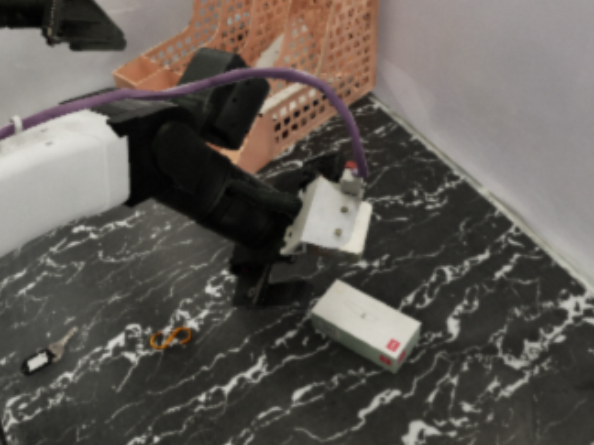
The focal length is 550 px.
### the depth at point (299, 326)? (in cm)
62.3 centimeters

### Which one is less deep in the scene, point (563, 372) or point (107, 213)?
Point (563, 372)

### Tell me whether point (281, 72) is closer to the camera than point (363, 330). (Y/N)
Y

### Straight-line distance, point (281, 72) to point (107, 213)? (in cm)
56.3 centimeters

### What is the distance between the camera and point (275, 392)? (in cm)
56.9 centimeters

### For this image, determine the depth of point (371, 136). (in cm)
84.8 centimeters

